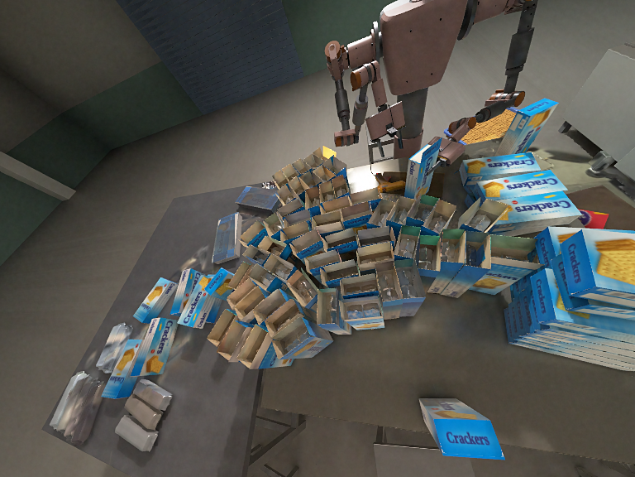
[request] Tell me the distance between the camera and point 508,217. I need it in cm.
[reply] roughly 71.4 cm
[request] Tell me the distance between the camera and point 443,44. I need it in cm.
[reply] roughly 82.8 cm
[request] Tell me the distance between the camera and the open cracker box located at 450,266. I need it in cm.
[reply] roughly 54.7 cm
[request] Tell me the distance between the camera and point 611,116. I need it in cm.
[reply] roughly 139.8 cm
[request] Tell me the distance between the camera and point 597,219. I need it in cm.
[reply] roughly 89.7 cm
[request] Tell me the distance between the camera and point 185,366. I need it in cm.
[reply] roughly 92.7 cm
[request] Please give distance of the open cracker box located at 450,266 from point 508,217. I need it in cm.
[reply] roughly 40.8 cm
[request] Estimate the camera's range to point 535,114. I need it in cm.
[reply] roughly 75.4 cm
